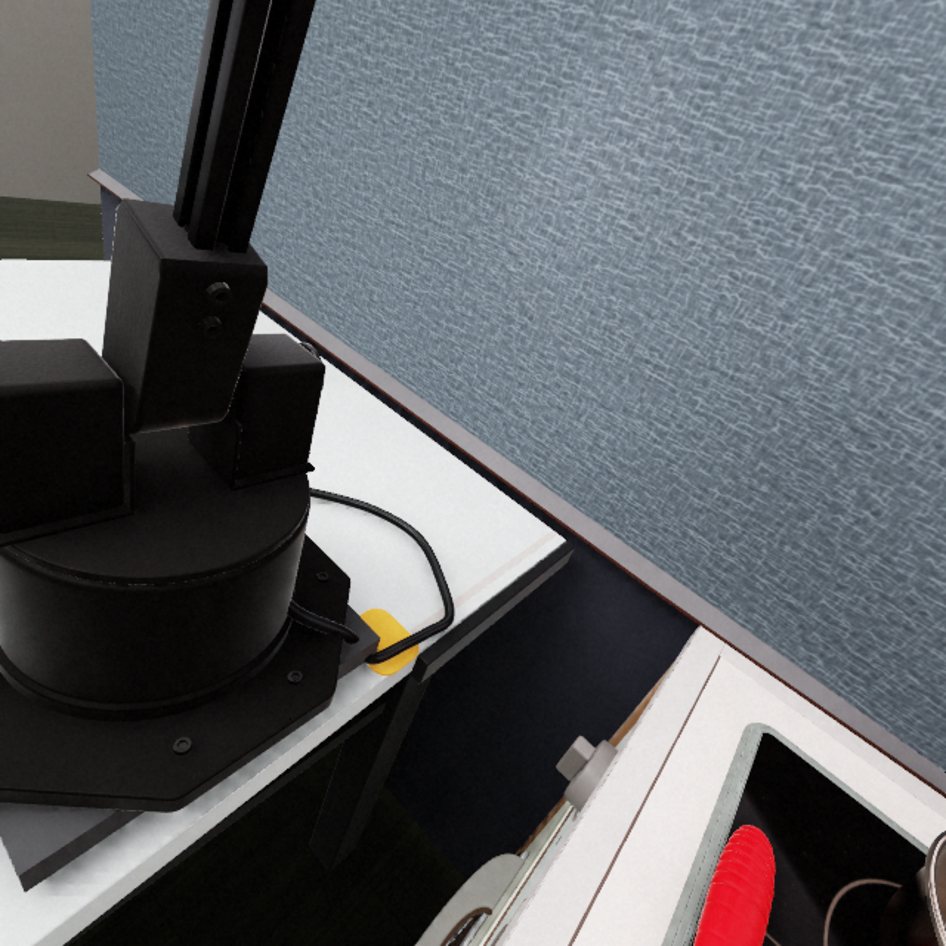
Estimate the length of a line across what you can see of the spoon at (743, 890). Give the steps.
True size ≈ 2.4 cm
Opposite edges: (711, 882), (772, 898)
Size in pixels = √((772 - 711)² + (898 - 882)²) = 63 px
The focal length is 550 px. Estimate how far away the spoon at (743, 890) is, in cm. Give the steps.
Depth = focal length × true size / size in pixels = 550 × 2.4 / 63 = 21.0 cm
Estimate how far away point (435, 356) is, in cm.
45.4
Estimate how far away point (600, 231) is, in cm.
34.3
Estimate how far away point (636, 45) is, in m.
0.303
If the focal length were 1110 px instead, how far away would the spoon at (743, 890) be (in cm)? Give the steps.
Depth = focal length × true size / size in pixels = 1110 × 2.4 / 63 = 42.3 cm
